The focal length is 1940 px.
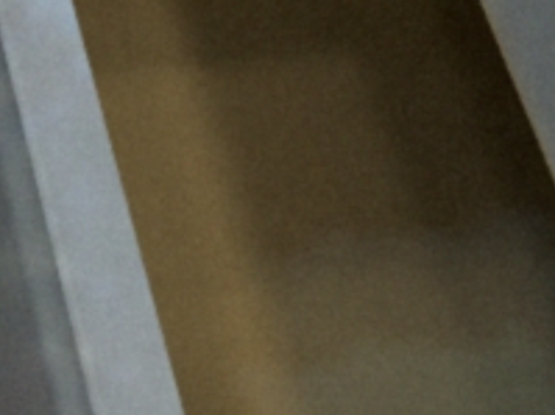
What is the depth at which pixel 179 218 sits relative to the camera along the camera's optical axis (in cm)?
48.7

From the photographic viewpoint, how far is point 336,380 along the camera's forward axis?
1.545 feet

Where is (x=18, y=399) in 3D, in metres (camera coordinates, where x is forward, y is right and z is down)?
(0.353, -0.047, 0.035)

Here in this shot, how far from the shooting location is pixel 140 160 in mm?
494

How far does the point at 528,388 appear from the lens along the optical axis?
0.480m

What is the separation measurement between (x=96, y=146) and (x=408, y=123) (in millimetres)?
189

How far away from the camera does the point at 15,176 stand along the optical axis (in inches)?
13.40

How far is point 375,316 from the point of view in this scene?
0.483 meters

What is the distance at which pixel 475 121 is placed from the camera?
522 millimetres

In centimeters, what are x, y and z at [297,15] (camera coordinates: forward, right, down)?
(53.0, 0.5, -5.2)

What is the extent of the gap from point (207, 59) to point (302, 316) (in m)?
0.079

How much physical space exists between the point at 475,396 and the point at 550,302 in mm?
36

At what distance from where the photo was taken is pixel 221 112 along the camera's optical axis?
50.7cm

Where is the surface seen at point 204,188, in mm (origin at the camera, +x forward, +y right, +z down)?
(493, -18, -5)

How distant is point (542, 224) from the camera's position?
1.666ft
